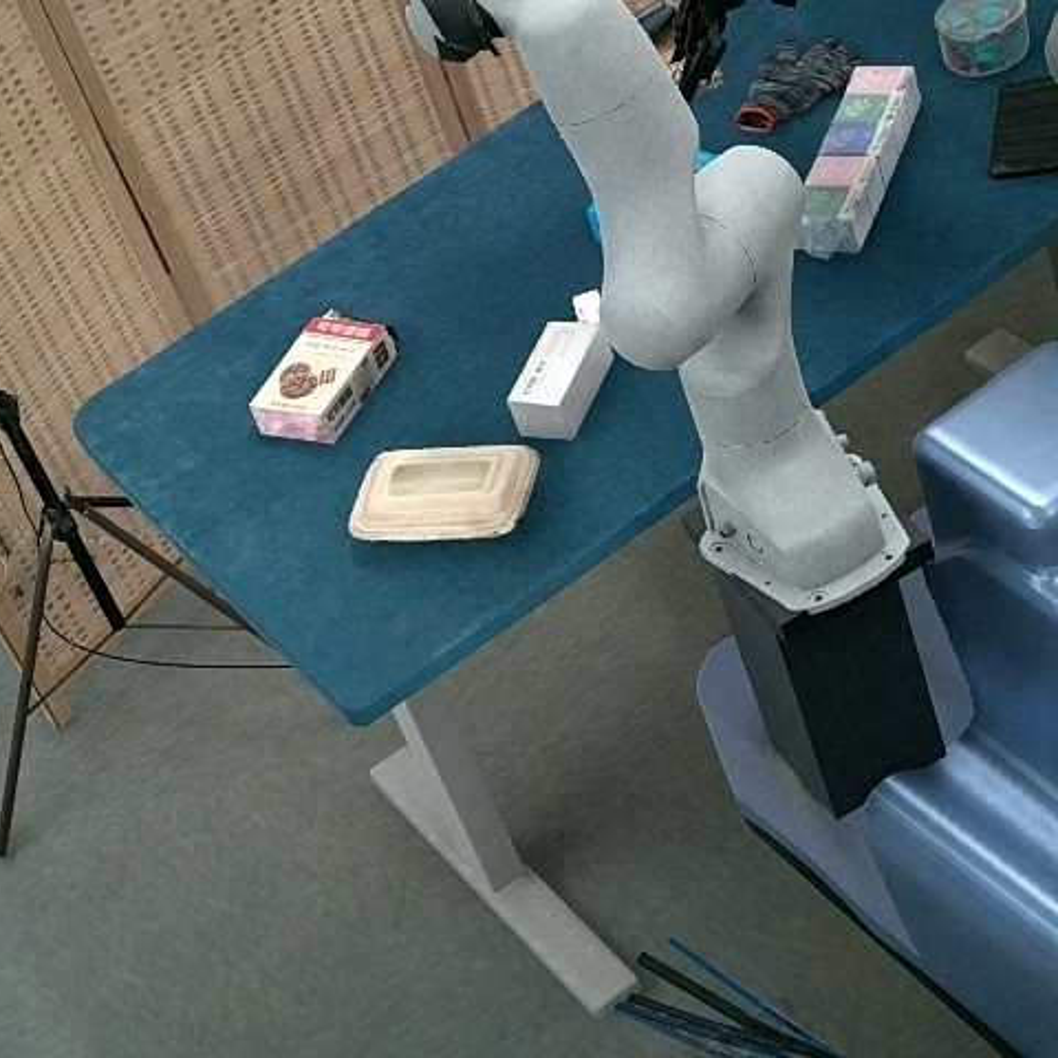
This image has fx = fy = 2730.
[request] I want to know how far the gray knitted glove at pixel x=825, y=69 is from the light stand at pixel x=60, y=527. Measure in metres. A rough figure will do.
[reply] Approximately 1.2 metres.
[request] 0.1 metres: is the white rectangular box at pixel x=569, y=391 wider than that? Answer yes or no.
[reply] No.
[request] Tell me which of the white rectangular box at pixel x=569, y=391 and the light stand is more distant from the lens.
[reply] The light stand.
